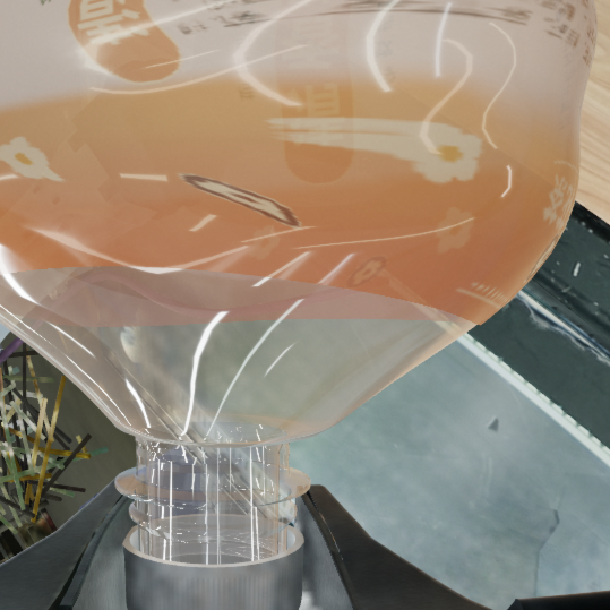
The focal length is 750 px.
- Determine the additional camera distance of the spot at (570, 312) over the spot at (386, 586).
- The spot at (570, 312) sits 33.2cm further back.
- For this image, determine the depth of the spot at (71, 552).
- Roughly 9.3cm.
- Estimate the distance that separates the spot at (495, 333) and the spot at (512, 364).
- Around 2.3cm, point to point.
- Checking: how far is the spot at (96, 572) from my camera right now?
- It's 9.2cm away.
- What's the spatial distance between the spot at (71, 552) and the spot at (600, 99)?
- It's about 34.1cm.
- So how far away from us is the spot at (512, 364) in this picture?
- That's 46.2cm.
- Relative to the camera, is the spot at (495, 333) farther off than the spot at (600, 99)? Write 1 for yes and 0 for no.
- 1
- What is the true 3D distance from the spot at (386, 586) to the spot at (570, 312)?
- About 36.4cm apart.
